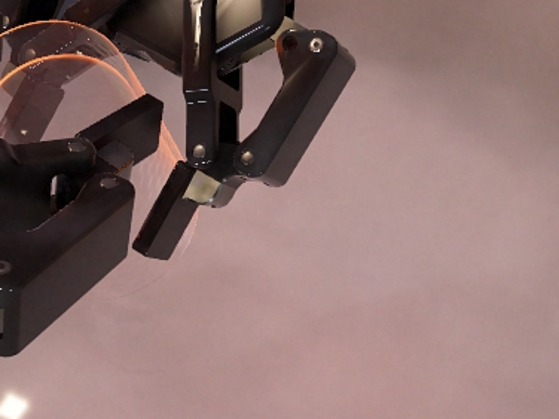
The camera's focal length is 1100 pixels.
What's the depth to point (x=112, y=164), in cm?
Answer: 34.1
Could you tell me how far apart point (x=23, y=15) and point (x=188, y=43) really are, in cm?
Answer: 7.7
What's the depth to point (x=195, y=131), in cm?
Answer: 40.5
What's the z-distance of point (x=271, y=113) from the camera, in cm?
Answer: 39.6
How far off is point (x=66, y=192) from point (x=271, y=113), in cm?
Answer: 9.2
